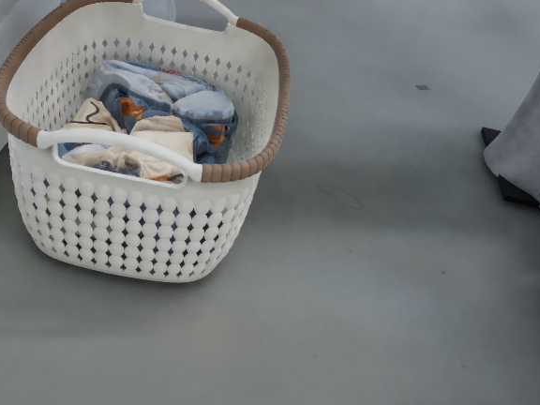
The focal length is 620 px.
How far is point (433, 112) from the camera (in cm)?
95.0
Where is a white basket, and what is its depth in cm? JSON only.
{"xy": [86, 25], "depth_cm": 65.1}
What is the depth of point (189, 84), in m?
0.698
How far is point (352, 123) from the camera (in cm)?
87.1
